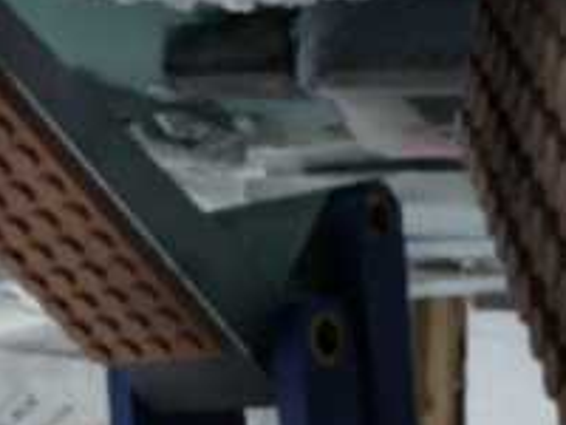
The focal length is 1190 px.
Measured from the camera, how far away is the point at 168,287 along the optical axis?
0.122m

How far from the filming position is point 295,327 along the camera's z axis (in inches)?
5.07

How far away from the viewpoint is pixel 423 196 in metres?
0.269

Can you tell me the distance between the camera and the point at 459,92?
16.4cm

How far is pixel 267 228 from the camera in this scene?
146 millimetres

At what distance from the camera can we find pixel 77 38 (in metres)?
0.202

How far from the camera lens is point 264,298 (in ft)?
0.432

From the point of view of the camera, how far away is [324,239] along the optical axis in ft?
0.464

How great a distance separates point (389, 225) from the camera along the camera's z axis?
144 mm
